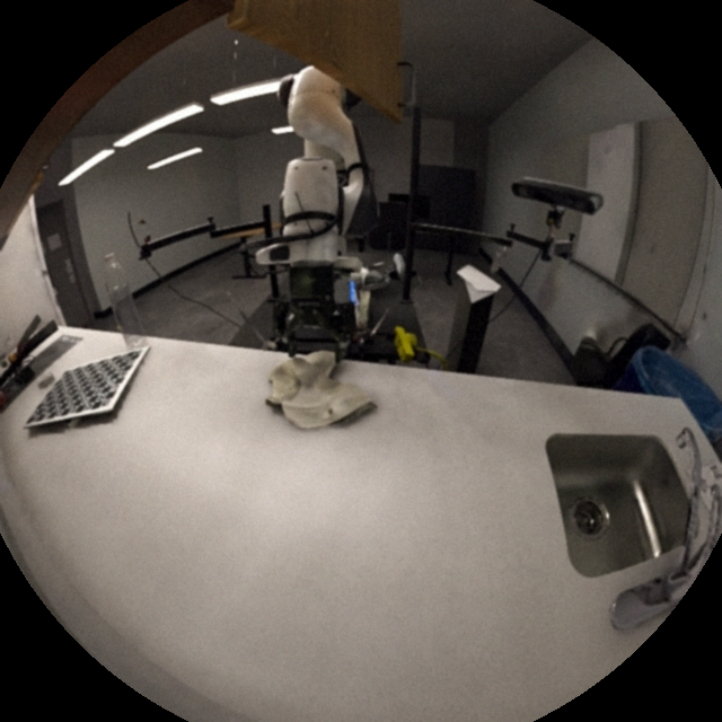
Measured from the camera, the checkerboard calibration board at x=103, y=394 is 0.438 m away.
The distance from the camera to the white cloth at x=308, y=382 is 0.481 m.
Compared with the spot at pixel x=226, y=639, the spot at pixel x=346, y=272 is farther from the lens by 0.321 m.
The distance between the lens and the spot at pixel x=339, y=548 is 0.269 m.
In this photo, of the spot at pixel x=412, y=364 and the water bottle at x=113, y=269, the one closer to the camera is the water bottle at x=113, y=269.
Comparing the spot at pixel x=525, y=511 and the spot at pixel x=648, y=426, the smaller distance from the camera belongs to the spot at pixel x=525, y=511.
